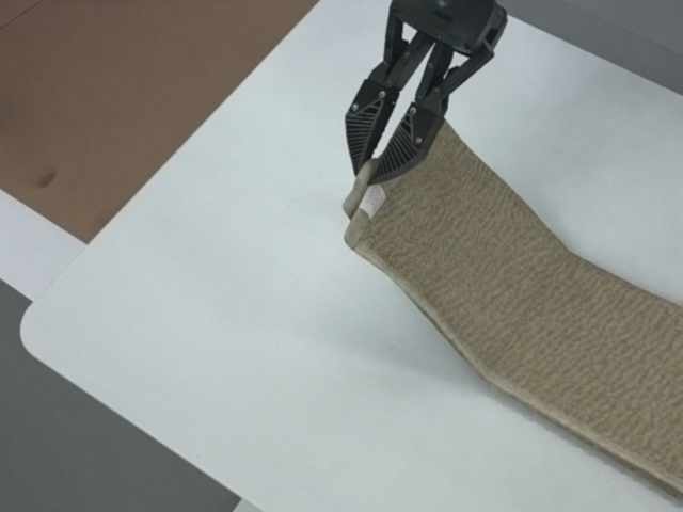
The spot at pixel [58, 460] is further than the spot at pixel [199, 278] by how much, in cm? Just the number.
74.6
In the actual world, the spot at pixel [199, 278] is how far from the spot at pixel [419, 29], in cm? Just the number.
32.3
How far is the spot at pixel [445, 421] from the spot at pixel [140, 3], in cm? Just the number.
157.0
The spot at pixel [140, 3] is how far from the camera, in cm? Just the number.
228.1
